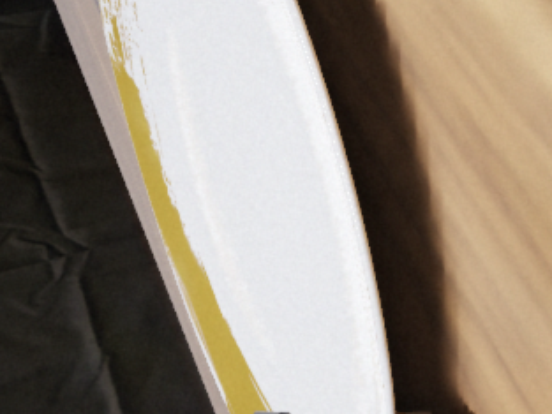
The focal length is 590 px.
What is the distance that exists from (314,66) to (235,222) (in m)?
0.152

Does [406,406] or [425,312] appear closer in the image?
[425,312]

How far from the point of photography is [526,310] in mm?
85

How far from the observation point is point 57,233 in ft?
2.162

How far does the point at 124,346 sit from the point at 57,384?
6.2 cm

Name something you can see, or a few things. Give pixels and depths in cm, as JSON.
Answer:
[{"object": "white plate", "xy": [247, 282], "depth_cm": 25.2}]

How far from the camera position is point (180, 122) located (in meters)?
0.286

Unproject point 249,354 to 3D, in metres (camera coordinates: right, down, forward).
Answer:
(-0.010, 0.070, 0.281)

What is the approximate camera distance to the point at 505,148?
81mm

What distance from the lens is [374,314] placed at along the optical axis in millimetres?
96

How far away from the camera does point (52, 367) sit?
0.569 metres

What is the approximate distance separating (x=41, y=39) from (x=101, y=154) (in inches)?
8.53

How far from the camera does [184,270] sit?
1.088 feet

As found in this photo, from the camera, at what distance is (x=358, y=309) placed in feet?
0.433

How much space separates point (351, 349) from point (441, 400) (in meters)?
0.034

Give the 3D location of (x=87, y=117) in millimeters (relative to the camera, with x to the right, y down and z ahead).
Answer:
(-216, -106, 764)
